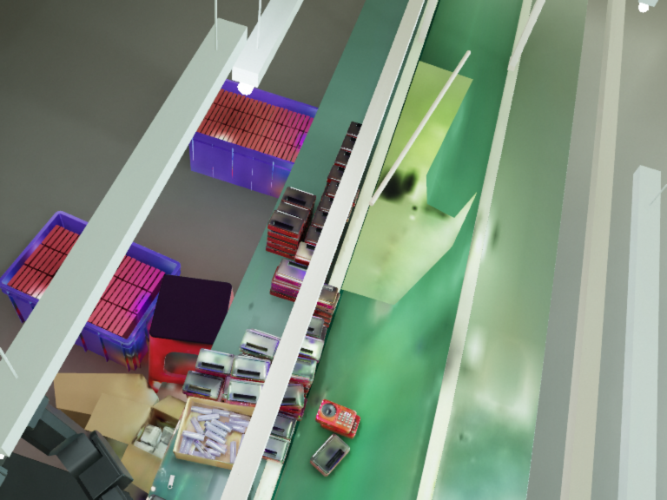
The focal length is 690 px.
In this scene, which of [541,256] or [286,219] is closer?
[286,219]

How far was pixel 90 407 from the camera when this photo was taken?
263.7 centimetres

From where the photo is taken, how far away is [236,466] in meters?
0.90

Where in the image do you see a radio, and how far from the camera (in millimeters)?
(340, 422), 2123 millimeters

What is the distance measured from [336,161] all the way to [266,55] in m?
1.32

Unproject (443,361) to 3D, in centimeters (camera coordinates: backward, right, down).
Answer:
(-235.8, 37.3, 37.9)

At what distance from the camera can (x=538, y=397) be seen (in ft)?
7.63

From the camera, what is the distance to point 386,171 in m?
2.79

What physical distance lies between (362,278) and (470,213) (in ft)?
1.82

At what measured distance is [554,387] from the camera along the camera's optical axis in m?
3.19

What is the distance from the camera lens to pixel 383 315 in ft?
7.96

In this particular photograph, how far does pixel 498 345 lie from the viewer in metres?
2.42

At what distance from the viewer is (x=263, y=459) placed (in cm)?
208.8

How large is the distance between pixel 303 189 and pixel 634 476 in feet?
5.67

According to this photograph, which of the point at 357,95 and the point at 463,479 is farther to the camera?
the point at 357,95

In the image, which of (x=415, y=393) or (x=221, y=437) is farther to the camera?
(x=415, y=393)

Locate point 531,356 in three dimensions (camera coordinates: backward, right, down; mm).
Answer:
(-2409, 688, 369)

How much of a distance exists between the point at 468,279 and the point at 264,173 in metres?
1.31
